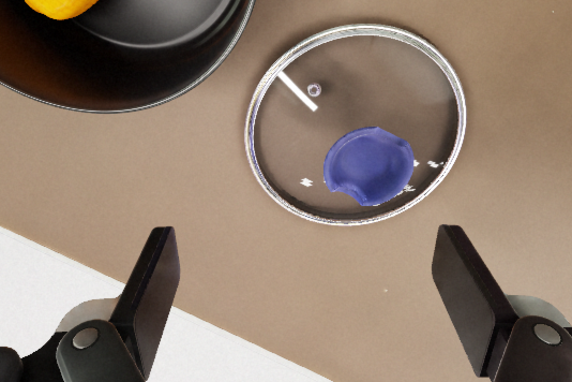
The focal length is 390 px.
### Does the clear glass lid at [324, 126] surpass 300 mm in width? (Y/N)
N

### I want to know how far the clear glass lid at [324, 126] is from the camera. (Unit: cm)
28 cm

